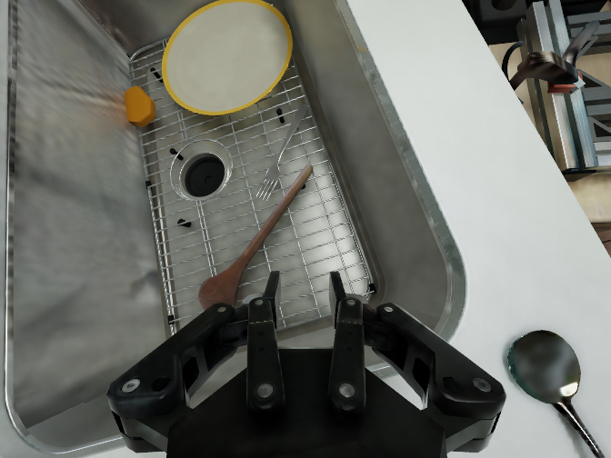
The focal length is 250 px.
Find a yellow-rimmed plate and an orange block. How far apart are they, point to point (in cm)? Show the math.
Yellow-rimmed plate: pixel (241, 33), depth: about 50.8 cm
Orange block: pixel (136, 98), depth: about 49.9 cm
Gap in the image plane: about 25.3 cm
Depth gap = 50.8 - 49.9 = 0.9 cm
Total distance = sqrt(gap in the image plane^2 + depth gap^2) = sqrt(25.3^2 + 0.9^2) = 25.3 cm
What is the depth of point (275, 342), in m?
0.097
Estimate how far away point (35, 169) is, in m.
0.307
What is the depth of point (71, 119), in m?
0.372
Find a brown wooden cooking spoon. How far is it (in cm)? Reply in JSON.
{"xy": [226, 279], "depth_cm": 41.5}
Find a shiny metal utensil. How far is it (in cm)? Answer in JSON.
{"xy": [553, 360], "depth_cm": 15.4}
